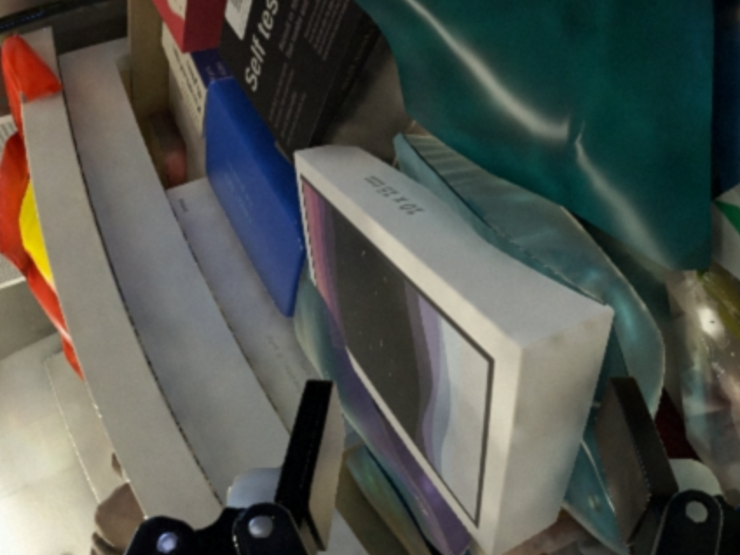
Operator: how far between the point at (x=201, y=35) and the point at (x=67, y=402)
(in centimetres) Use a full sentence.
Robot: The 3D distance between the point at (x=201, y=35) and the point at (x=67, y=402) comes to 75.2 cm.
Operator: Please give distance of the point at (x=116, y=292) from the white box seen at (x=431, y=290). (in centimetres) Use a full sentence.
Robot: In the real scene, the point at (x=116, y=292) and the white box seen at (x=431, y=290) are separated by 22.0 cm, point to point.
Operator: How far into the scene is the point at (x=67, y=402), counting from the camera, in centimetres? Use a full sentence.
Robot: The distance from the camera to the point at (x=67, y=402) is 78.5 cm.
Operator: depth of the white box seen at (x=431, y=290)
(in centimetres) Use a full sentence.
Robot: The distance between the camera and the white box seen at (x=431, y=290) comes out to 13.3 cm.
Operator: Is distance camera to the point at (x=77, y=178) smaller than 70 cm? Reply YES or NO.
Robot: YES
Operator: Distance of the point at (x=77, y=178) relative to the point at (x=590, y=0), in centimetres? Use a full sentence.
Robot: Going straight from the point at (x=590, y=0) to the point at (x=77, y=178) covers 33.3 cm.
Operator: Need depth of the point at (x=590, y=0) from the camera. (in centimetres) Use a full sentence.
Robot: The camera is separated from the point at (x=590, y=0) by 9.3 cm.
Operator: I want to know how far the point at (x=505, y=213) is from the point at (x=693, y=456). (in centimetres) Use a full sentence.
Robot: distance from the point at (x=505, y=213) to the point at (x=693, y=456) is roughly 11.0 cm
